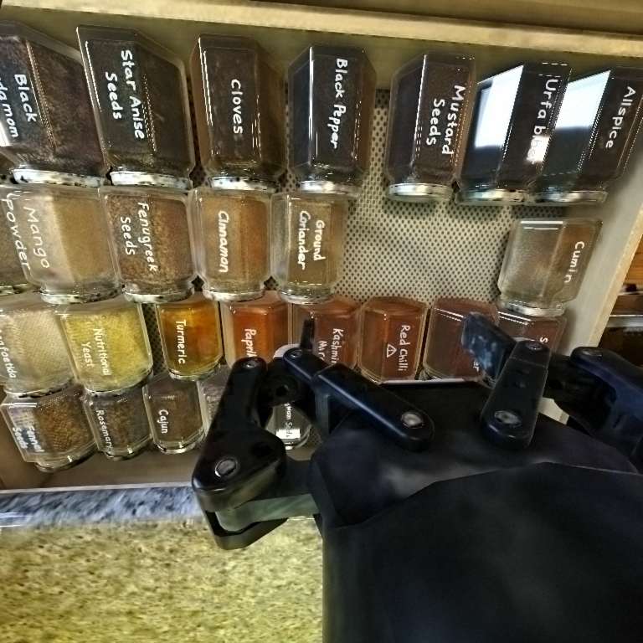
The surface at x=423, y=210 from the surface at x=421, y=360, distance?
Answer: approximately 19.4 centimeters
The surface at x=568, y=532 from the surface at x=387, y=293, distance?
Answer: approximately 31.1 centimeters
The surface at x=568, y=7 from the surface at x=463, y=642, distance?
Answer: approximately 32.6 centimeters
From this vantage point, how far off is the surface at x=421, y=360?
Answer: approximately 37.0 centimeters
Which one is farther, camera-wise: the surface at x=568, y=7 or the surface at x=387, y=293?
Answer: the surface at x=387, y=293
